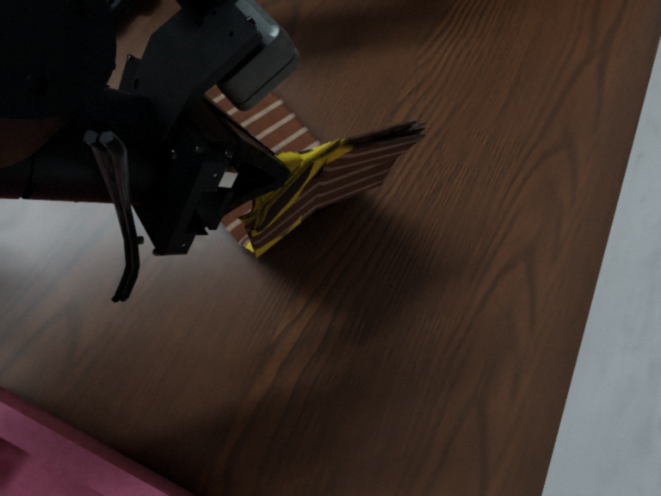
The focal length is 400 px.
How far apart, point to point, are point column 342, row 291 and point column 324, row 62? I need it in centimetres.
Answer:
33.5 cm or so.
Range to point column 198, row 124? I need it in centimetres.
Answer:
19.9 cm or so.
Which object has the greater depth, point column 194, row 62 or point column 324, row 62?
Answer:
Looks like point column 324, row 62.
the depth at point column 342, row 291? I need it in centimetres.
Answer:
49.1 cm, roughly.
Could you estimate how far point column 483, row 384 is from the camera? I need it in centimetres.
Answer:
Roughly 48.1 cm from the viewpoint.
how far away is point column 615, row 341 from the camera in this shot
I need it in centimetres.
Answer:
Point column 615, row 341 sits about 45.9 cm away.
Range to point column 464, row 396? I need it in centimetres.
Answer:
It's 47.4 cm away.
